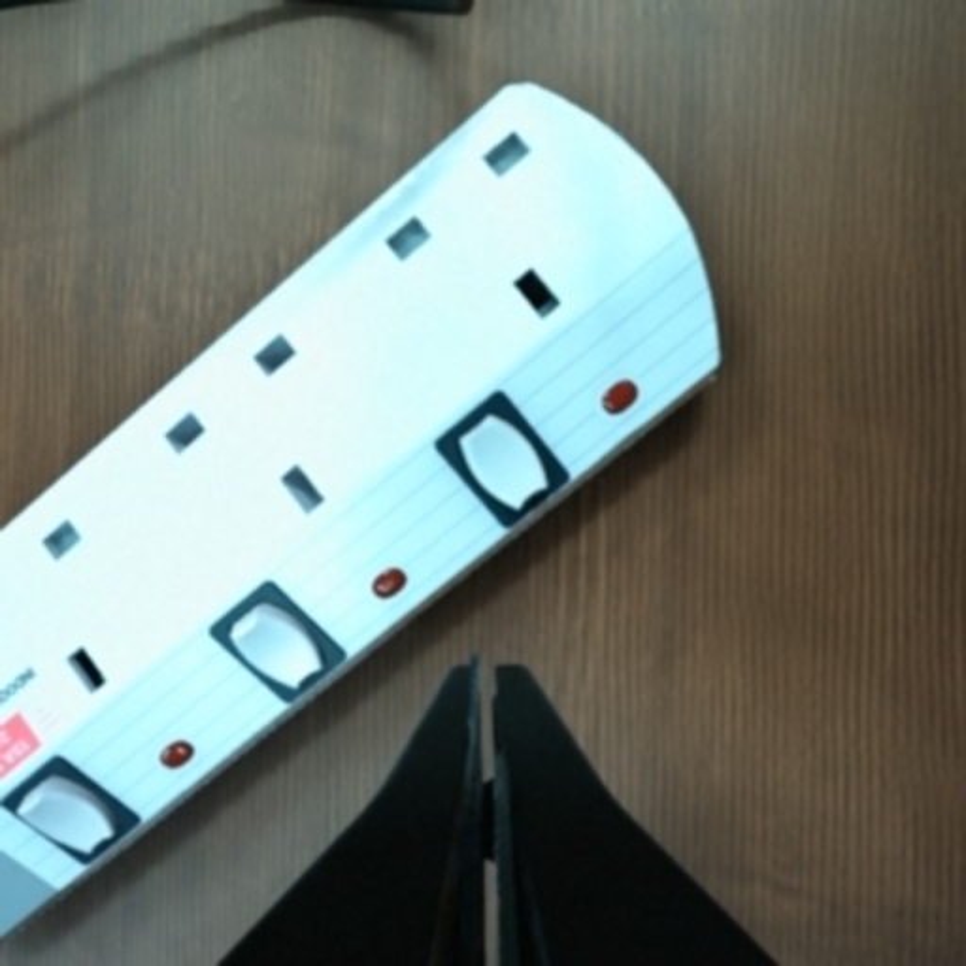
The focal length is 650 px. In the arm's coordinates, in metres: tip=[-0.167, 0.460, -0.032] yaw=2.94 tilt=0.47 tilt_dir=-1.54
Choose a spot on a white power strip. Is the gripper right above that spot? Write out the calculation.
White power strip: at (412, 463)
Spot straight below the gripper: (508, 626)
Error right in the picture ≈ -0.014 m
Error up in the picture ≈ 0.034 m
Picture right, in the arm's axes = (cos(yaw), sin(yaw)) = (cos(2.94), sin(2.94)) = (-0.980, 0.200)
Picture up, in the arm's axes = (-sin(yaw), cos(yaw)) = (-0.200, -0.980)
Move = error right × picture right + error up × picture up = -0.014 × (-0.980, 0.200) + 0.034 × (-0.200, -0.980) = (0.007, -0.036) m
Target = tip + move = (-0.167, 0.460) + (0.007, -0.036) = (-0.160, 0.424) m
Distance to move = √(0.007² + (-0.036)²) = 0.037 m
Lined up (within 0.02 m)? 0.037 ≥ 0.02, so no
